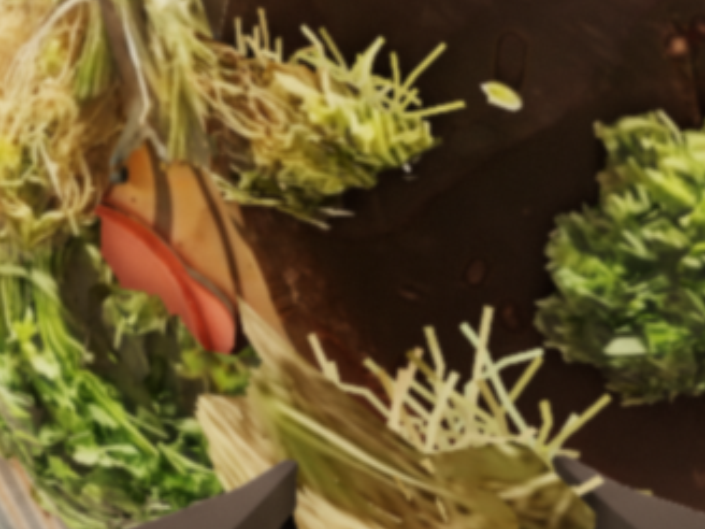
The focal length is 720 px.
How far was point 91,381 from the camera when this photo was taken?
1.067ft

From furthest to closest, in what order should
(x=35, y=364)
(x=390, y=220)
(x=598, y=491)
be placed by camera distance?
(x=35, y=364) → (x=390, y=220) → (x=598, y=491)

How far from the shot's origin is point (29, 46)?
28.5 cm

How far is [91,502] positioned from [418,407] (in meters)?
0.269

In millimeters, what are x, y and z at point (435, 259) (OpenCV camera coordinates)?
(32, -2, 274)

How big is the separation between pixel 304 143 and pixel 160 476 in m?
0.184

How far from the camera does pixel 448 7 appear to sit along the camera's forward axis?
23.5 centimetres

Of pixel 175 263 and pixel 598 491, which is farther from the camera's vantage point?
pixel 175 263

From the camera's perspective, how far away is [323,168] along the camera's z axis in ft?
0.738

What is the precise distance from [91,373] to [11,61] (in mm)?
146

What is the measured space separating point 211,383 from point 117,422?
1.94 inches

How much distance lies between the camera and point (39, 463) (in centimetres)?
35.2

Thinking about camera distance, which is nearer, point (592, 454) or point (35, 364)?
point (592, 454)

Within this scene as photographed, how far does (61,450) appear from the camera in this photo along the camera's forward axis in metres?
0.340

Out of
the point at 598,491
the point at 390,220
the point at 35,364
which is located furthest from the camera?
the point at 35,364

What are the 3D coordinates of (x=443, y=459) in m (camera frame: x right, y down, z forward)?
(0.017, 0.038, 0.136)

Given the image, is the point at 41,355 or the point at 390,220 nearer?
the point at 390,220

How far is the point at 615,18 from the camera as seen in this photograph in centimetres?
22.1

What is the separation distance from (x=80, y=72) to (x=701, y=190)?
0.844 ft

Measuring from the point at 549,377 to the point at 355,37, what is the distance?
0.153 m

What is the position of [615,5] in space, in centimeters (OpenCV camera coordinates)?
(8.8, -8.6, 21.9)

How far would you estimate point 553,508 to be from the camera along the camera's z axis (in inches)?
4.99

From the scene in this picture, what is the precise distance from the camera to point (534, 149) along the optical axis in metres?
0.247
